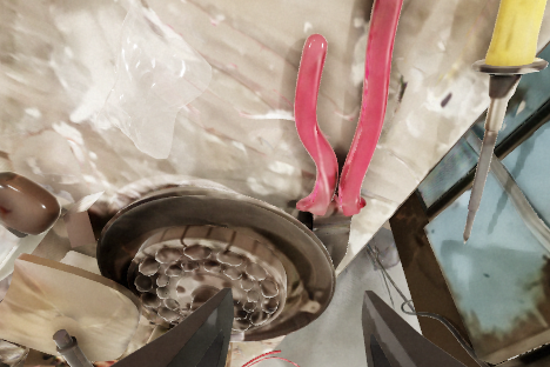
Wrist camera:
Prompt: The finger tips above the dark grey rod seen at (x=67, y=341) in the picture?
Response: Yes.

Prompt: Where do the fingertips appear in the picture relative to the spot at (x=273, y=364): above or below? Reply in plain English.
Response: The fingertips appear above the spot at (x=273, y=364) in the picture.

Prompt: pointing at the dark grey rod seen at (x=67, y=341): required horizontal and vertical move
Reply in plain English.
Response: Move 17.7 cm to the left and 10.9 cm down.

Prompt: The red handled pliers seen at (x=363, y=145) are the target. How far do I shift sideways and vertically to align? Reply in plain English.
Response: Go 4.0 cm to the right and 3.8 cm up.

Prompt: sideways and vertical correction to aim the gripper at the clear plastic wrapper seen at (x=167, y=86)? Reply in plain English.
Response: 7.4 cm to the left and 7.3 cm up.

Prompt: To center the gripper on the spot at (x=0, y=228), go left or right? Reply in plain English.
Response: Left, no doubt.

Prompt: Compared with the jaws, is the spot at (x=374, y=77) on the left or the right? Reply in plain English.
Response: Pretty sure it's right.

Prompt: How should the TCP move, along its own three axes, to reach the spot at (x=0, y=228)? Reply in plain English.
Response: The hand-frame displacement from the fingertips to the spot at (x=0, y=228) is 20.8 cm to the left, 1.9 cm down and 8.5 cm forward.

